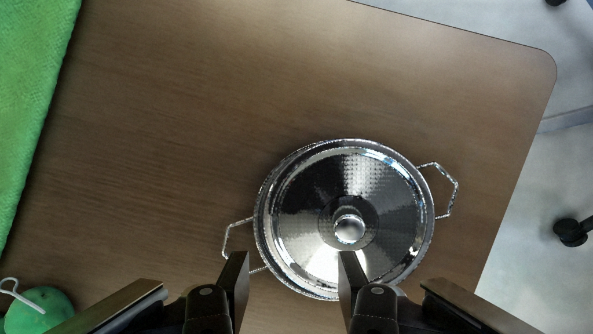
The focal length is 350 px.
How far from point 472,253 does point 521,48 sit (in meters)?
0.13

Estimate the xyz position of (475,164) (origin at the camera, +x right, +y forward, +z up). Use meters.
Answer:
(0.116, 0.229, 0.002)

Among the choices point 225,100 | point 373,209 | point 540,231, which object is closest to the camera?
point 373,209

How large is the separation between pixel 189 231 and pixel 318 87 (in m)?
0.13

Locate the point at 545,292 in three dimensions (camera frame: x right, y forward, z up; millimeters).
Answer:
(722, 1027, -363)

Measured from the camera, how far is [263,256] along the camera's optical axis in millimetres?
211

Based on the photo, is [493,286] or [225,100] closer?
[225,100]

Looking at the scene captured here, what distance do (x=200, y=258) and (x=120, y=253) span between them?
5.5cm

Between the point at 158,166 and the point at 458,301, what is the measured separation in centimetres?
19.3

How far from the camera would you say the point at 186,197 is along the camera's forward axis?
0.773 ft

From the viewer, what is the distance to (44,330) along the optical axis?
0.734ft

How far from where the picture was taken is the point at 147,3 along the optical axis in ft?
0.69

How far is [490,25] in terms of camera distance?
88.1cm

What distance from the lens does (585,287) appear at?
40.28 inches

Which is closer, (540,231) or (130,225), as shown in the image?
(130,225)

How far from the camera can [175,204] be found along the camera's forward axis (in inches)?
9.32

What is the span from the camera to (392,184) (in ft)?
0.66
